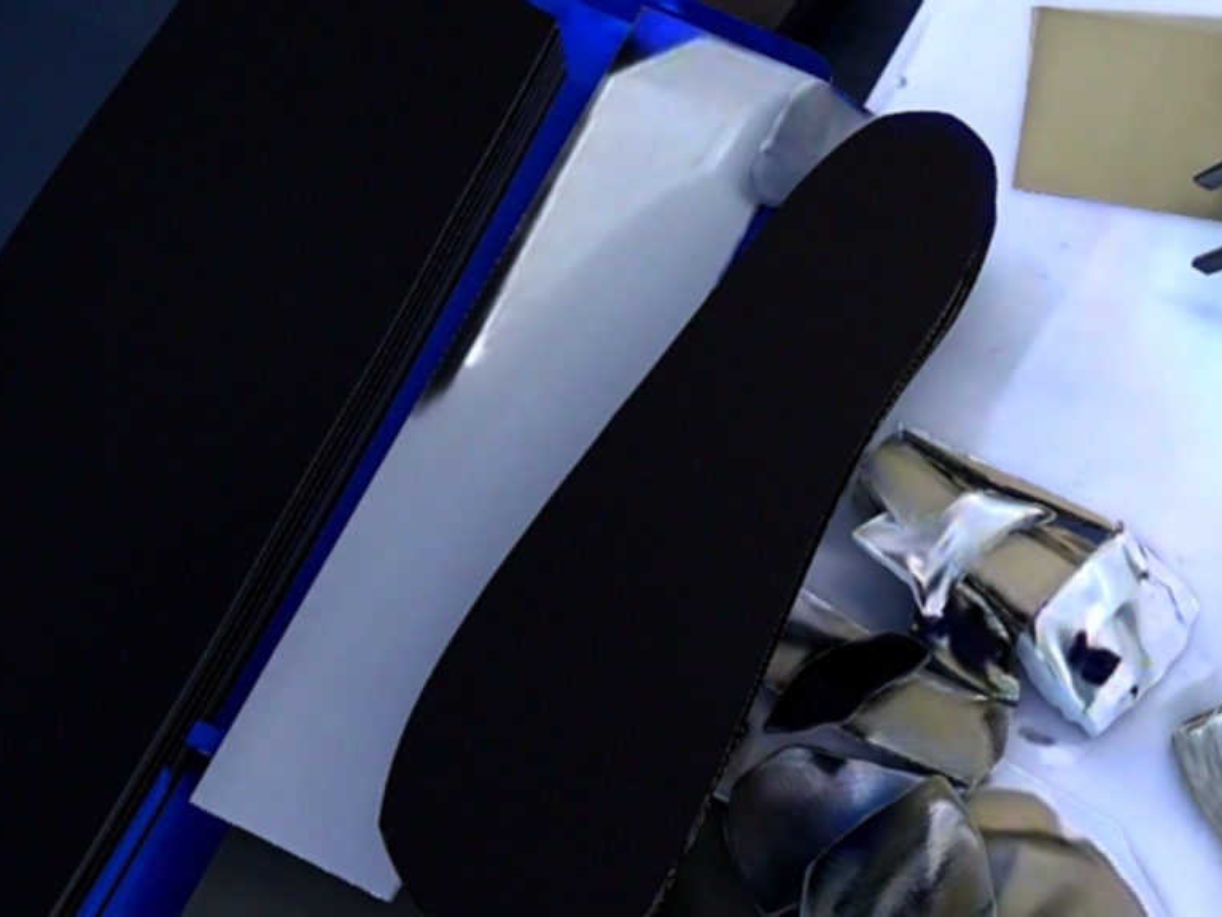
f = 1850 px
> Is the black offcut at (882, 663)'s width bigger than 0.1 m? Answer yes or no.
no
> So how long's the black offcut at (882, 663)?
~0.14 m
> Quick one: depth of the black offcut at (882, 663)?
~1.46 m
